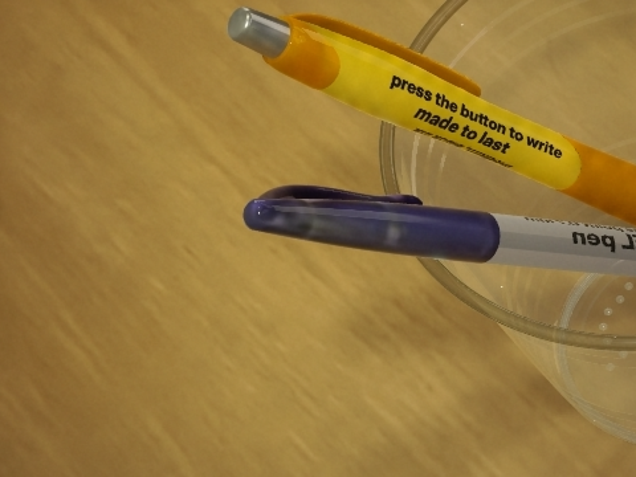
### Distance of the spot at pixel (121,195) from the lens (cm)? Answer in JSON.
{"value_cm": 67.5}

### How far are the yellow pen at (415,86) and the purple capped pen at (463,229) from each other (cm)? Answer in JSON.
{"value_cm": 3.0}

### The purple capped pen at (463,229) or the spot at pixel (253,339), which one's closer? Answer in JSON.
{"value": "purple capped pen at (463,229)"}

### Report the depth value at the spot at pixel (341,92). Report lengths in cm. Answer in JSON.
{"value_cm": 56.2}

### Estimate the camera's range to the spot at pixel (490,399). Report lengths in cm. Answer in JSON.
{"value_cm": 62.8}

